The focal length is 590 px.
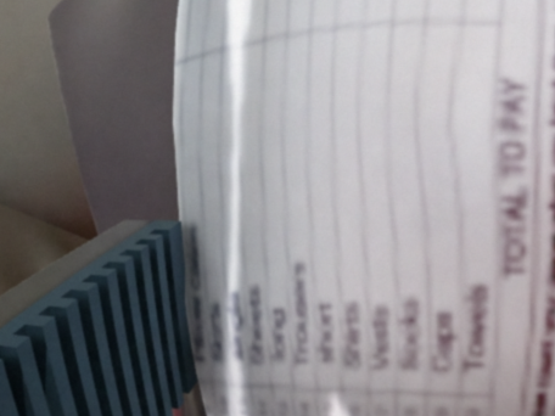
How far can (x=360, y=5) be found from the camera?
0.067 metres

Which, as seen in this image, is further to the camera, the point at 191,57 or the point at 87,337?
the point at 191,57

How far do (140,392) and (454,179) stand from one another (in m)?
0.044

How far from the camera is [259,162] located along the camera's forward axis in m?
0.073

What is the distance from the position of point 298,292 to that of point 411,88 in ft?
0.089

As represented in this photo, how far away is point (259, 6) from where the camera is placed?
0.248 ft

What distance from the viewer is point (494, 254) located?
0.059 m

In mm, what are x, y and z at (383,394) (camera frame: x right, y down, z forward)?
(12, 21, 65)

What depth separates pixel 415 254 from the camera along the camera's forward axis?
0.062 m

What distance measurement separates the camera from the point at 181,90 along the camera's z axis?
0.267ft

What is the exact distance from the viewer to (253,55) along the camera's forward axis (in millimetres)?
75

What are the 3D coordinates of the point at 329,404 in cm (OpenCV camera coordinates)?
(0.6, 2.4, 6.8)

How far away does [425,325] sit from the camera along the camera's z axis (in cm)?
6.2

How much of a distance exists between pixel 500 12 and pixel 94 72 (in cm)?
25.6

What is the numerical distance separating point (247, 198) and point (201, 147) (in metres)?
0.011

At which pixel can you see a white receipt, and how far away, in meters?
[427, 29], 0.062 meters
